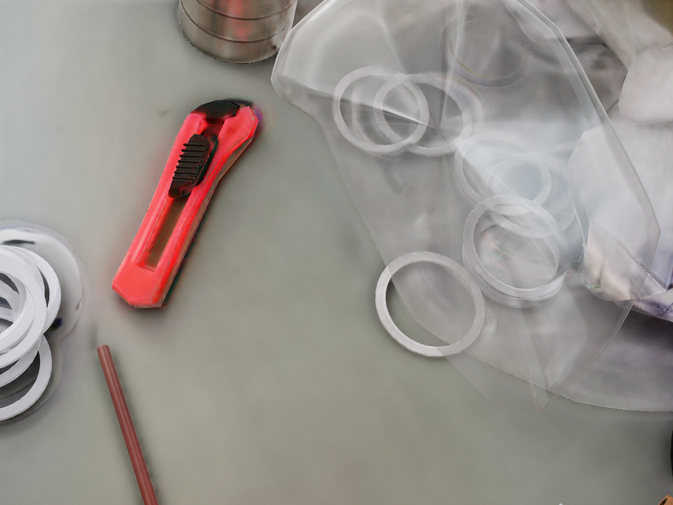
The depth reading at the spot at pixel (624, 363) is 52.0 cm.
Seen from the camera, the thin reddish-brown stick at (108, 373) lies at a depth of 45.8 cm.
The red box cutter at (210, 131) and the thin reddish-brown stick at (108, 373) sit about 15.3 cm from each other.
